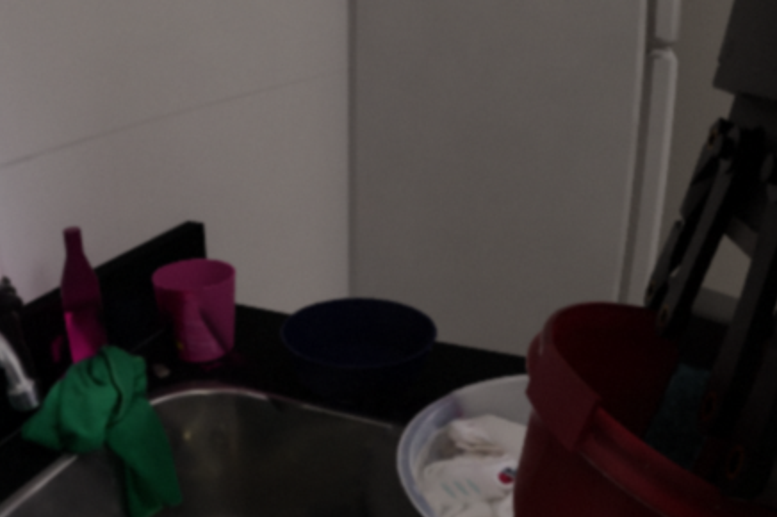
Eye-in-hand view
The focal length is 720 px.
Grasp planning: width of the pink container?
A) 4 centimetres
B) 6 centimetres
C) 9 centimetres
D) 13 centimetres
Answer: C
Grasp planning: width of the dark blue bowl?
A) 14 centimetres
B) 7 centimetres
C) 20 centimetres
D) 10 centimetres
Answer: A
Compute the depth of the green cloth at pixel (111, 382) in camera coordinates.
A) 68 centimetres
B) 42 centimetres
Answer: A
